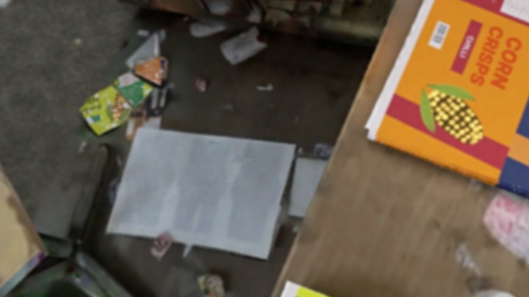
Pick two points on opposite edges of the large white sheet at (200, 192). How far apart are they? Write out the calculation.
Real size ~ 30.2 cm
Endpoints: (191, 246), (211, 134)
Size in pixels = sqrt((211 - 191)**2 + (246 - 134)**2) = 114 px
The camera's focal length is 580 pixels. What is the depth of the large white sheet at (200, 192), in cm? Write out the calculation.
Distance = focal length * real size / size in pixels = 580 * 30.2 / 114 = 153.6 cm
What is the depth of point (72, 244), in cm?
143.5
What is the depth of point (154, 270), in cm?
148.4
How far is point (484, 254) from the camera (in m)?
0.662
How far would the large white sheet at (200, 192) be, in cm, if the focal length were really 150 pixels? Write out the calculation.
Distance = focal length * real size / size in pixels = 150 * 30.2 / 114 = 39.7 cm
